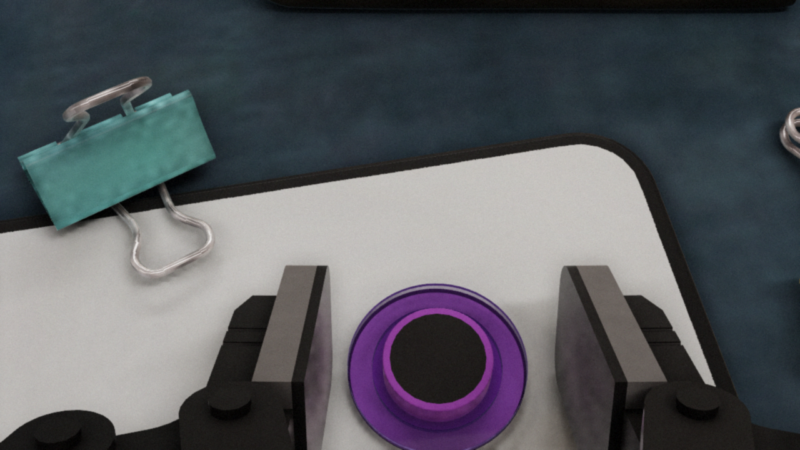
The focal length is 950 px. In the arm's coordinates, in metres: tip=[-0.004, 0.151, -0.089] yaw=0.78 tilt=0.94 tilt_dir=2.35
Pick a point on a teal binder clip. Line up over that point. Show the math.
Teal binder clip: at (180, 143)
Going straight down, the gripper lands at: (445, 347)
Error right in the picture ≈ -0.048 m
Error up in the picture ≈ 0.041 m
Picture right, in the arm's axes = (cos(yaw), sin(yaw)) = (cos(0.78), sin(0.78)) = (0.711, 0.703)
Picture up, in the arm's axes = (-sin(yaw), cos(yaw)) = (-0.703, 0.711)
Move = error right · picture right + error up · picture up = -0.048 · (0.711, 0.703) + 0.041 · (-0.703, 0.711) = (-0.063, -0.005) m
Goal = tip + move = (-0.004, 0.151) + (-0.063, -0.005) = (-0.067, 0.146) m
Length of the move = √((-0.063)² + (-0.005)²) = 0.063 m
Lined up before moving (within 0.02 m)? 0.063 ≥ 0.02, so no
